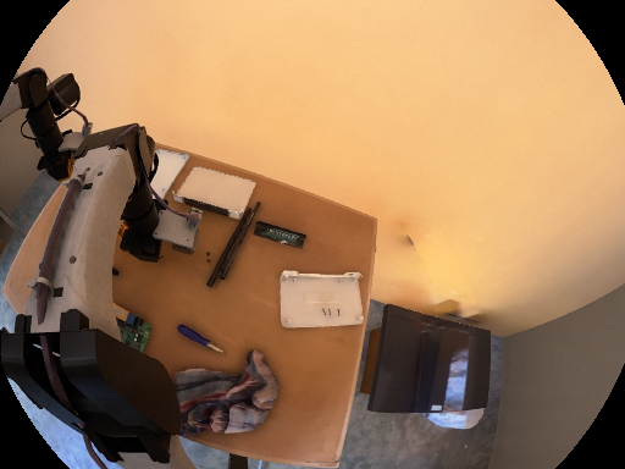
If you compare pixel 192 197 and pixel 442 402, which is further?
pixel 442 402

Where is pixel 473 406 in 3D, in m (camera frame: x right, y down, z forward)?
(0.806, 0.862, 0.742)

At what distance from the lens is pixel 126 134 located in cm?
16.4

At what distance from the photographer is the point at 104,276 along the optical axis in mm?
116

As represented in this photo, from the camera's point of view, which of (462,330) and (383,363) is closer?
(383,363)

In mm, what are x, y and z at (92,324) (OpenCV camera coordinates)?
(-120, 49, 79)

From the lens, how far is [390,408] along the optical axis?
27.15 inches

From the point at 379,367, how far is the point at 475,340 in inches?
25.13

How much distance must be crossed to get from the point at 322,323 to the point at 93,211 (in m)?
0.403

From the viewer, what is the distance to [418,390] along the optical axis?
75.0cm

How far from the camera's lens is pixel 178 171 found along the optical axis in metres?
0.497

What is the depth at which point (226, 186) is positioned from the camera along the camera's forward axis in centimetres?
52.0

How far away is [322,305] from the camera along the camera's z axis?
0.442 meters

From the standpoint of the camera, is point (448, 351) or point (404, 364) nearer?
point (404, 364)

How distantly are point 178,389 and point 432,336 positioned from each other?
39.69 inches

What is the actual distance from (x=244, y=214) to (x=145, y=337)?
0.324 m

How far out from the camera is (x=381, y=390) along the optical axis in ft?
2.377
